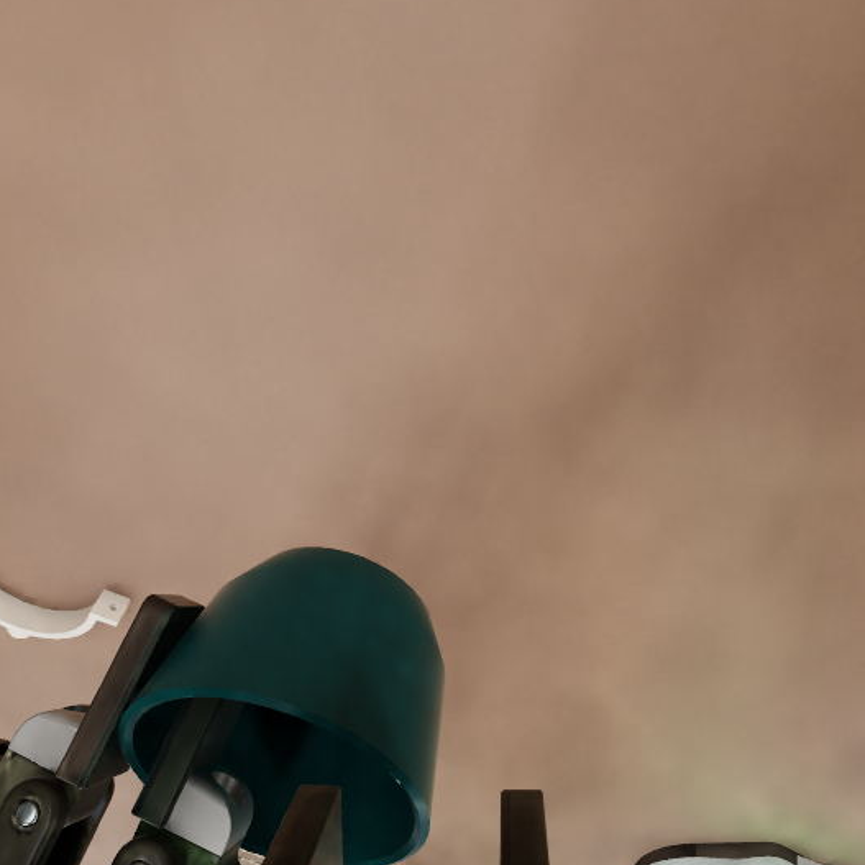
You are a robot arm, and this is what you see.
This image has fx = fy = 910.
What lateral offset separates pixel x=137, y=186 from the gripper's fingertips? 16.2 cm to the left
how far left right up down to get on pixel x=693, y=28 8.4 cm to the right, 20.7 cm up
End effector frame, image vertical: up or down toward pixel x=137, y=186? up
How far must you still advance to be level with pixel x=137, y=186? 28.4 cm
Fingertips: closer than 17 cm to pixel x=460, y=12? Answer yes or no. no
